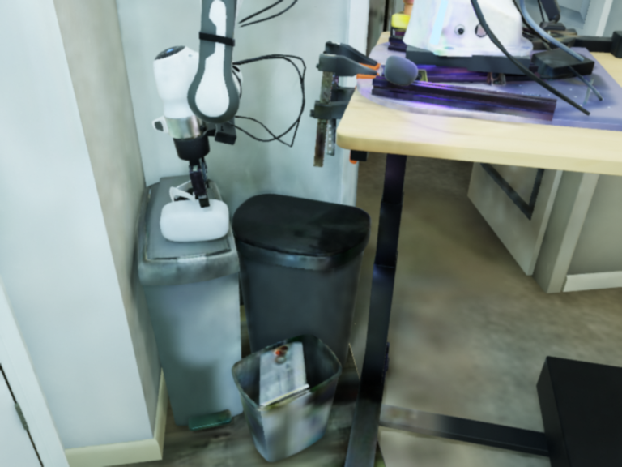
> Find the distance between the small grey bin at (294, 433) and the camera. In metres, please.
It's 1.44 m away.
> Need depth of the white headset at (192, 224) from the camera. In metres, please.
Maybe 1.27 m.
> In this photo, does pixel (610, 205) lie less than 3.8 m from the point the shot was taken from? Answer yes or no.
yes
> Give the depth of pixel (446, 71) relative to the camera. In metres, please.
Maybe 0.89 m.
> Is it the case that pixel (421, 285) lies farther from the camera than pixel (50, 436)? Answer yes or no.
yes
